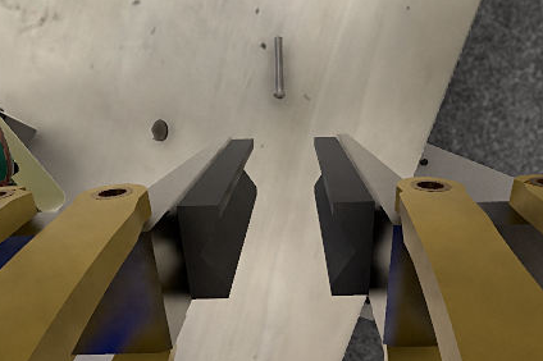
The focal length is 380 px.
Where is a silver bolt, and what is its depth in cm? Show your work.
Position in the image: (277, 51)
Edge pixels: (279, 36), (279, 98)
Apparent span = 98 - 36 = 62 px
Actual span ≈ 2.8 cm
Distance from the camera = focal length · actual span / apparent span = 380 · 2.8 / 62 = 17.2 cm
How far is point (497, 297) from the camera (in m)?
0.03
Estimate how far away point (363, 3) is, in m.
0.17
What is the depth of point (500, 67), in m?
0.90
